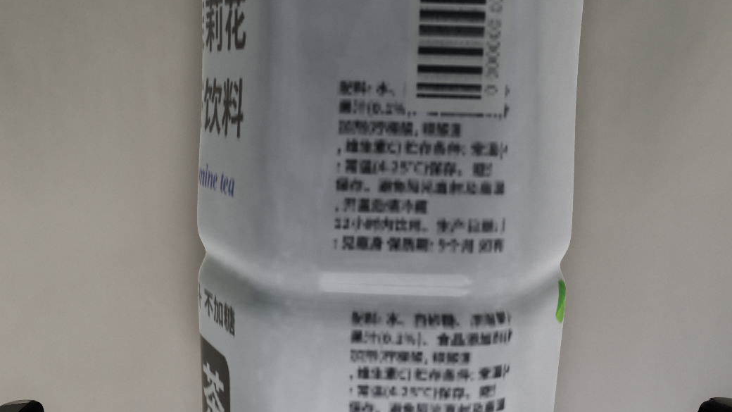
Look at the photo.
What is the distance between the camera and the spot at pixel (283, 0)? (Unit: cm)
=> 10.4 centimeters
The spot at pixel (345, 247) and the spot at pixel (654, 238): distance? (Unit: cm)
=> 9.1 centimeters
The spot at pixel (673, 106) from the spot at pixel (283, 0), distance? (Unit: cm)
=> 9.7 centimeters
